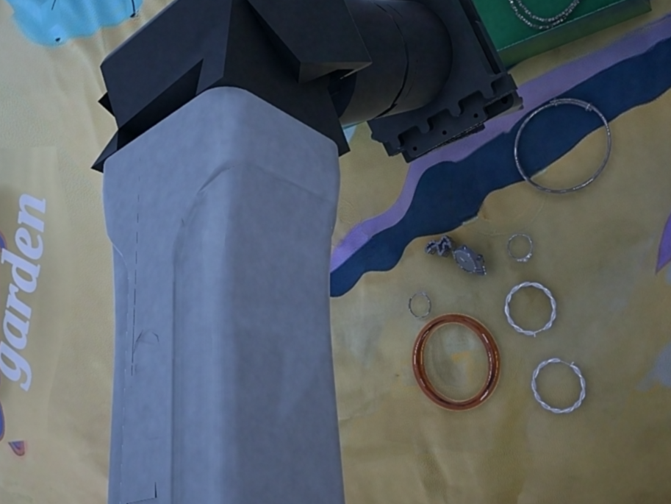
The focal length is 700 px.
[request] depth check: the thin silver bangle located at x=590, y=108 beyond point x=201, y=277?
[reply] yes
[request] depth check: point x=151, y=491 beyond the silver hoop earring located at x=558, y=411?
[reply] no
[request] depth check: the reddish-brown bangle located at x=461, y=320 beyond point x=142, y=399?
[reply] yes
[request] depth check: the silver wristwatch located at x=476, y=264 beyond point x=291, y=477?
[reply] yes
